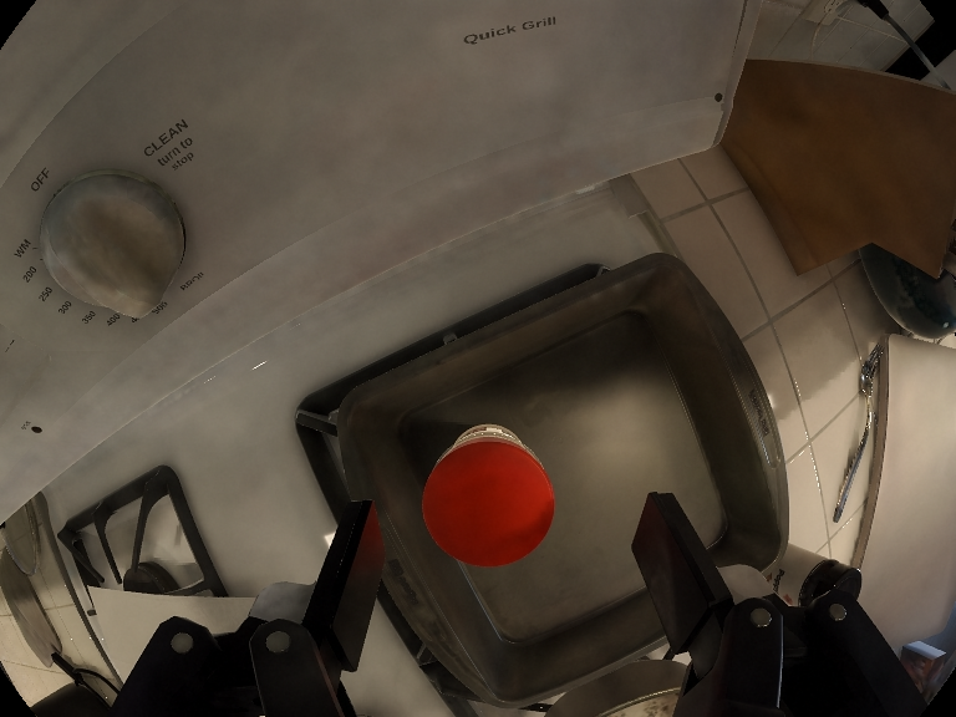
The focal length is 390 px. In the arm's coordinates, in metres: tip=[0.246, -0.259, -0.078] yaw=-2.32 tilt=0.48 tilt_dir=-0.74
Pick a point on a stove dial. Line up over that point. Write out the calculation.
Stove dial: pixel (132, 242)
Spot straight below the gripper: (506, 493)
Offset right in the picture ≈ -0.113 m
Offset up in the picture ≈ 0.073 m
Picture right, in the arm's axes = (cos(yaw), sin(yaw)) = (cos(-2.32), sin(-2.32)) = (-0.681, -0.732)
Picture up, in the arm's axes = (-sin(yaw), cos(yaw)) = (0.732, -0.681)
Move = offset right · picture right + offset up · picture up = -0.113 · (-0.681, -0.732) + 0.073 · (0.732, -0.681) = (0.130, 0.033) m
Goal = tip + move = (0.246, -0.259) + (0.130, 0.033) = (0.376, -0.226) m
Length of the move = √(0.130² + 0.033²) = 0.134 m
Lined up already (within 0.02 m)? 0.134 ≥ 0.02, so no
